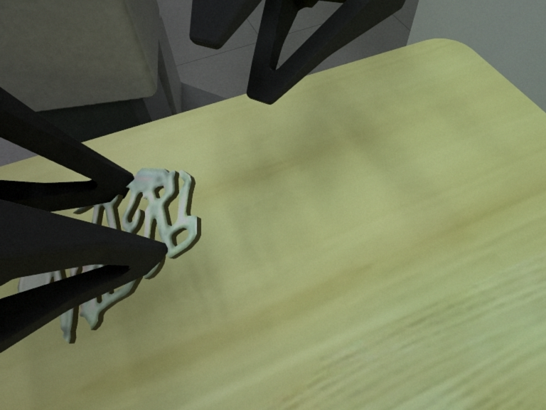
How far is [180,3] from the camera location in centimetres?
183.2

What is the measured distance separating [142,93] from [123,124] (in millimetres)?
64

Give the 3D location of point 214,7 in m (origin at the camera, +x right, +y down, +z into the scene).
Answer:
(-0.020, -0.067, 0.130)

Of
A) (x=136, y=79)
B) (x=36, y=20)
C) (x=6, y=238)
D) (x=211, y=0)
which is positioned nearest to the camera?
(x=6, y=238)

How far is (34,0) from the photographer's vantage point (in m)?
0.273

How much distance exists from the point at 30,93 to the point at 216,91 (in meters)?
1.194

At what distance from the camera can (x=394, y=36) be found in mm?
1628

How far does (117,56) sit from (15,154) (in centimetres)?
127.5

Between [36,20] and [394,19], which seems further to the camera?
[394,19]

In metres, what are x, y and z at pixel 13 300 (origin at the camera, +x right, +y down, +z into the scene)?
(-0.083, 0.030, 0.123)

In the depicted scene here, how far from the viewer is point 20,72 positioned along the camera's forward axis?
1.039 ft

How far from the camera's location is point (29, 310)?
0.400 feet

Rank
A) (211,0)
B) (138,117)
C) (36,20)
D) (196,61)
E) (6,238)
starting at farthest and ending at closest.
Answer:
(196,61), (138,117), (36,20), (211,0), (6,238)

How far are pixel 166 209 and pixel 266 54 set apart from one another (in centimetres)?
8.3

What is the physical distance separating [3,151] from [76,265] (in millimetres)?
1535

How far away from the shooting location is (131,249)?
0.422ft

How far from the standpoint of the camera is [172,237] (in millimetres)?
150

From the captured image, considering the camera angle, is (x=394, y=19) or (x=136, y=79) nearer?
(x=136, y=79)

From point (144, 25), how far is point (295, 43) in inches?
55.06

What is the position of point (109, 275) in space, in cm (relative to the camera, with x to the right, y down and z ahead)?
(-5.8, 2.5, 13.7)

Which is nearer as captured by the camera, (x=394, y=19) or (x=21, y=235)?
(x=21, y=235)

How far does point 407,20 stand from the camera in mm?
1690

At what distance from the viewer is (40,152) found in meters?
0.139
